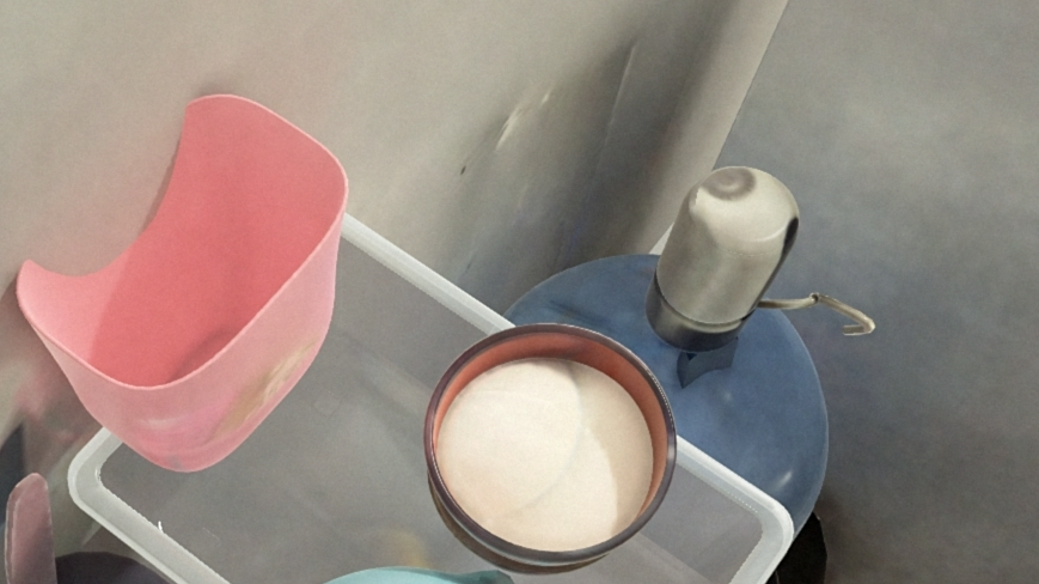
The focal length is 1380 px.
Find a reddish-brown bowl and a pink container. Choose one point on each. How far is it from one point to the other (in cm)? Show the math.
Reddish-brown bowl: pixel (521, 419), depth ≈ 67.3 cm
Pink container: pixel (164, 329), depth ≈ 69.2 cm
Offset across the image ≈ 18.4 cm
Depth offset = 69.2 - 67.3 = 1.9 cm
Distance = √(offset across the image² + depth offset²) = √(18.4² + 1.9²) = 18.5 cm
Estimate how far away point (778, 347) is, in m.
1.050
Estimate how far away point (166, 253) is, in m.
0.658
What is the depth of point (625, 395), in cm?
67.9
